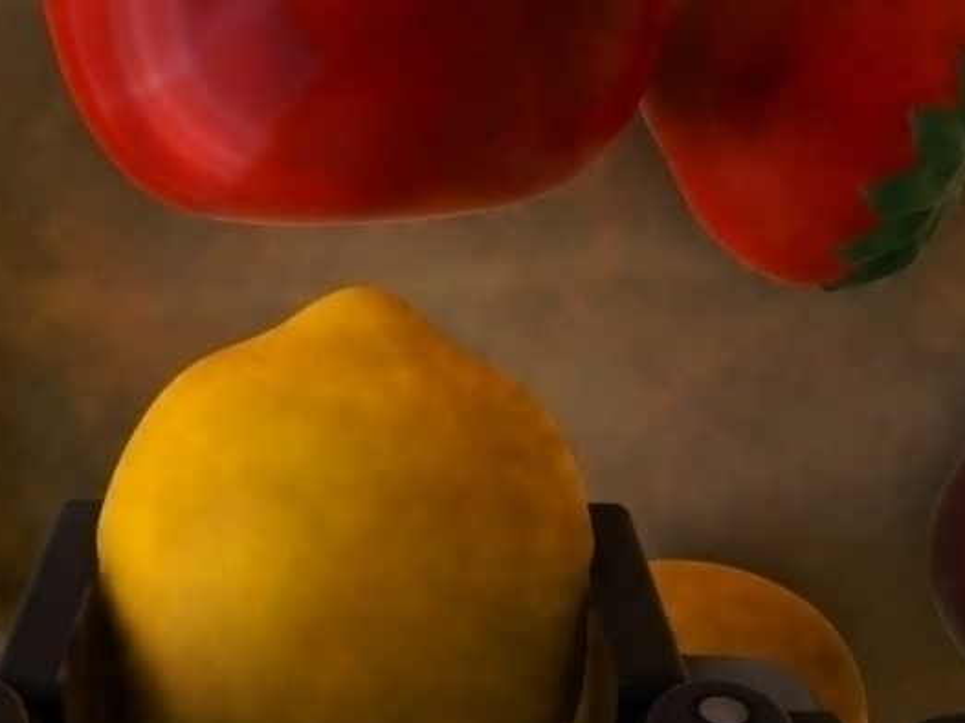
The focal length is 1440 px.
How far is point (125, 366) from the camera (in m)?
0.233
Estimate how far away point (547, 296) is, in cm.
22.8
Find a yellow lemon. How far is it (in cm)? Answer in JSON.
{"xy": [367, 701], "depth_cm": 12.8}
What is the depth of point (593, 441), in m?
0.239
